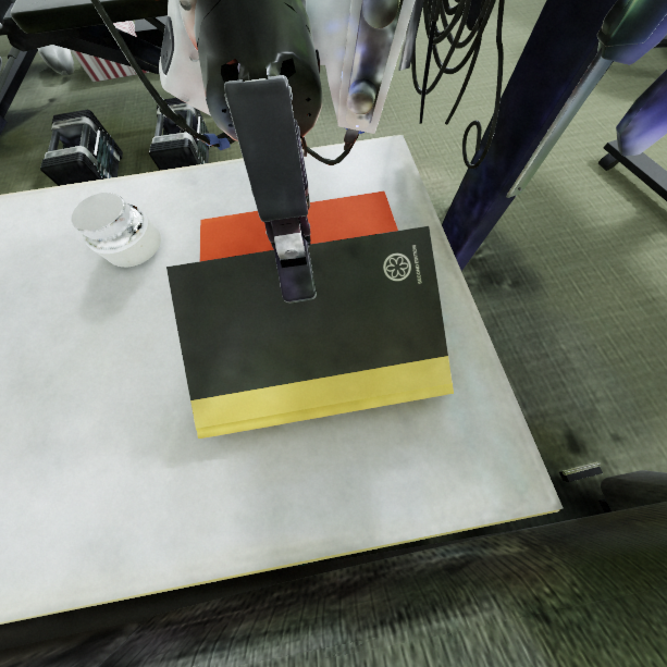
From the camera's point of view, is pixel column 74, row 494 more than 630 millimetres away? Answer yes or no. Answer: no
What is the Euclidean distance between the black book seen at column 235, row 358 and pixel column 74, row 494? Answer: 219 millimetres
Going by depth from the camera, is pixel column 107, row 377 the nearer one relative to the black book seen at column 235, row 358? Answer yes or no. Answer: no
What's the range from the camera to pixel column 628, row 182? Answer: 977 millimetres
